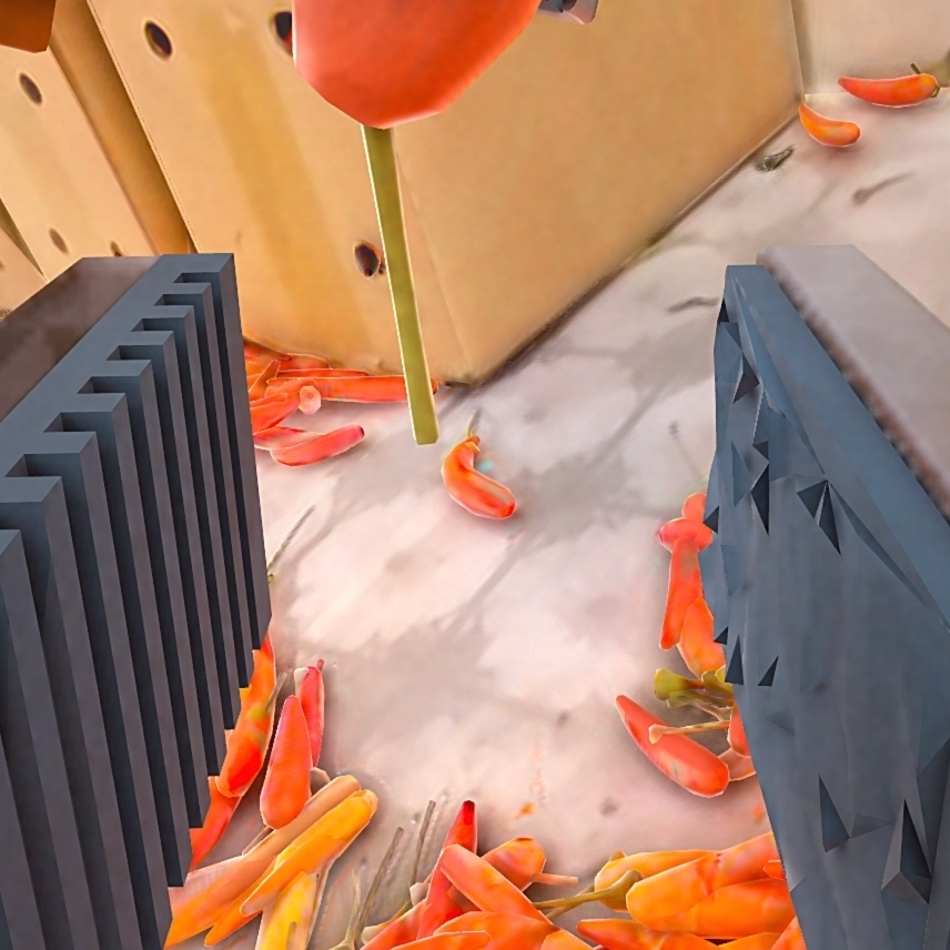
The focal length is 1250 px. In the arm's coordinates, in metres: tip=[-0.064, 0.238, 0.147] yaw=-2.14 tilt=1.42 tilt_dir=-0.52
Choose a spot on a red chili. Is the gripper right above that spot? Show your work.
Red chili: at (285, 772)
Where the gripper would land: below the image
Gap right in the image ≈ -0.121 m
Gap up in the image ≈ 0.170 m
Image right, in the arm's axes = (cos(yaw), sin(yaw)) = (cos(-2.14), sin(-2.14)) = (-0.539, -0.842)
Image up, in the arm's axes = (-sin(yaw), cos(yaw)) = (0.842, -0.539)
Move = gap right × image right + gap up × image up = -0.121 × (-0.539, -0.842) + 0.170 × (0.842, -0.539) = (0.208, 0.010) m
Target = tip + move = (-0.064, 0.238) + (0.208, 0.010) = (0.144, 0.248) m
Distance to move = √(0.208² + 0.010²) = 0.208 m
Lined up (within 0.02 m)? 0.208 ≥ 0.02, so no
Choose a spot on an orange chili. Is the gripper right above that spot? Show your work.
Orange chili: at (352, 816)
Where the gripper would land: below the image
Gap right in the image ≈ -0.102 m
Gap up in the image ≈ 0.154 m
Image right, in the arm's axes = (cos(yaw), sin(yaw)) = (cos(-2.14), sin(-2.14)) = (-0.539, -0.842)
Image up, in the arm's axes = (-sin(yaw), cos(yaw)) = (0.842, -0.539)
Move = gap right × image right + gap up × image up = -0.102 × (-0.539, -0.842) + 0.154 × (0.842, -0.539) = (0.185, 0.003) m
Target = tip + move = (-0.064, 0.238) + (0.185, 0.003) = (0.121, 0.241) m
Distance to move = √(0.185² + 0.003²) = 0.185 m
Lined up (within 0.02 m)? 0.185 ≥ 0.02, so no
